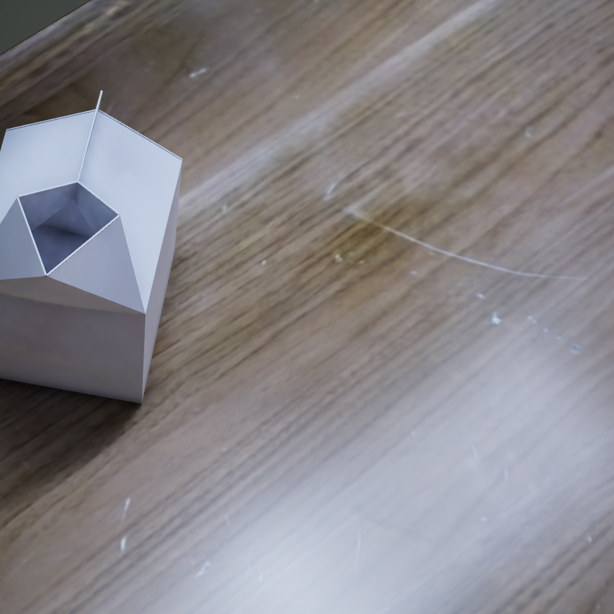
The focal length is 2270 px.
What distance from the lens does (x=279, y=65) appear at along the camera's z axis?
41.62 inches

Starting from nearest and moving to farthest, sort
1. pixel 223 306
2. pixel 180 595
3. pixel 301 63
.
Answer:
1. pixel 180 595
2. pixel 223 306
3. pixel 301 63

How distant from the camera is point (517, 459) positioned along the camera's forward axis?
3.192 ft

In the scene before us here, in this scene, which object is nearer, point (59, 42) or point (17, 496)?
point (17, 496)

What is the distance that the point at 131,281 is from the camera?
88.5 cm

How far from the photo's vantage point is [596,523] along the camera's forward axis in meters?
0.962

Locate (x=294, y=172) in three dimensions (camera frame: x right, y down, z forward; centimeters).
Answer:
(-0.6, -6.1, 103.0)

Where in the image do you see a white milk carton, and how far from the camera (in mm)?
(109, 246), 864 mm

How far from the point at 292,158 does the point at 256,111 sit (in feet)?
0.098

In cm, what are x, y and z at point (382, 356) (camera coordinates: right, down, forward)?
(3.3, 2.2, 99.0)

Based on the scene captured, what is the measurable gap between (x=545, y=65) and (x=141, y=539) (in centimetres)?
30.9

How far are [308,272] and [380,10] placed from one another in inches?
5.85

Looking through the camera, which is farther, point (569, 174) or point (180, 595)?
point (569, 174)

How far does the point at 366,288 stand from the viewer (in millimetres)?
1005

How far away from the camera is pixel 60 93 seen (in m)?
1.038

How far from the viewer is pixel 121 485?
949 mm

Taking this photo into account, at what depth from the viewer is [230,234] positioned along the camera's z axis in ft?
3.319

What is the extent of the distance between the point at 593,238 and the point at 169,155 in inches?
8.36
